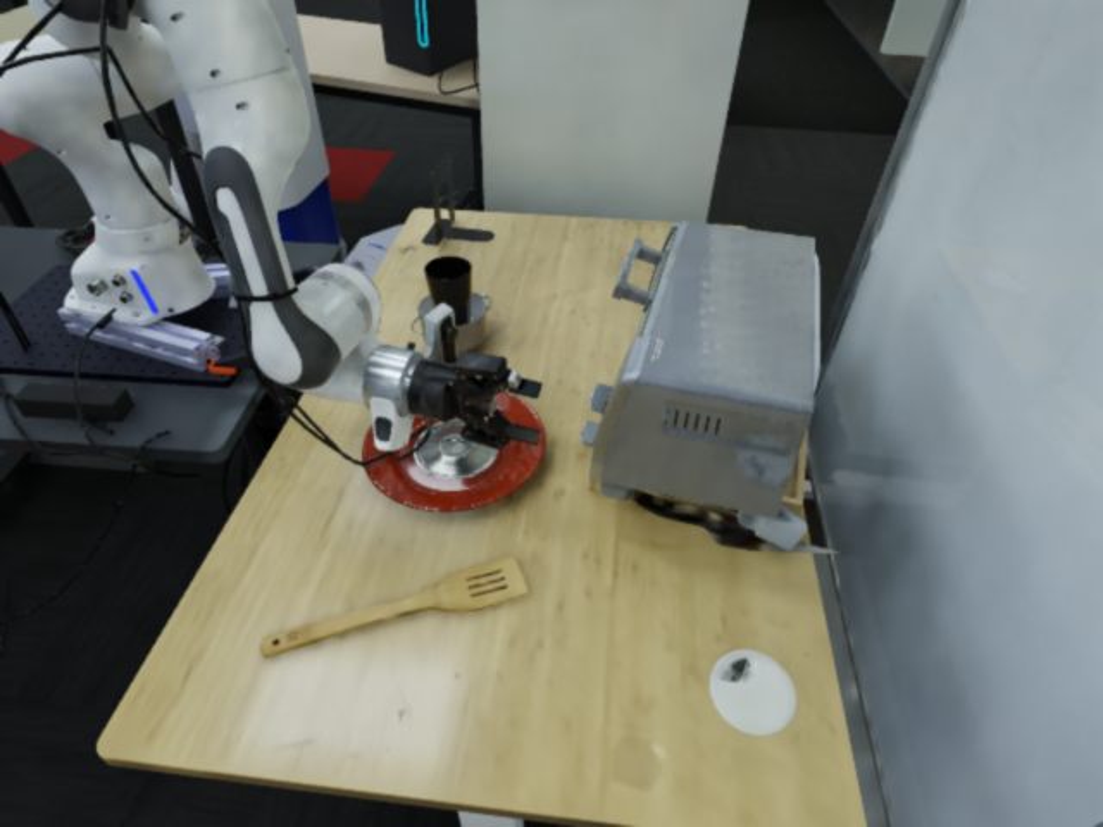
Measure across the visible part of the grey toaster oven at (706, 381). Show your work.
Physical span ≈ 20.1 cm
Endpoints: (619, 370), (813, 395)
Span in the image = √((813 - 619)² + (395 - 370)²) = 196 px
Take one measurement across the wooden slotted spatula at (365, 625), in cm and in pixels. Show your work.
Physical span ≈ 29.5 cm
Endpoints: (267, 658), (521, 573)
Span in the image = √((521 - 267)² + (658 - 573)²) = 268 px
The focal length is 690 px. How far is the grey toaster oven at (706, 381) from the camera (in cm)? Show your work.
Depth = focal length × physical span / span in the image = 690 × 20.1 / 196 = 70.8 cm
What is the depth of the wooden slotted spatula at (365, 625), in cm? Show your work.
Depth = focal length × physical span / span in the image = 690 × 29.5 / 268 = 76.0 cm
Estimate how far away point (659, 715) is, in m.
0.709
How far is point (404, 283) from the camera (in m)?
1.331
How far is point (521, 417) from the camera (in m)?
1.016
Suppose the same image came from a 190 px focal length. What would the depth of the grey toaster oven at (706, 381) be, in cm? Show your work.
Depth = focal length × physical span / span in the image = 190 × 20.1 / 196 = 19.5 cm
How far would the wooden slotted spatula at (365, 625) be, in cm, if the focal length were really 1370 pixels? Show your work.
Depth = focal length × physical span / span in the image = 1370 × 29.5 / 268 = 150.8 cm
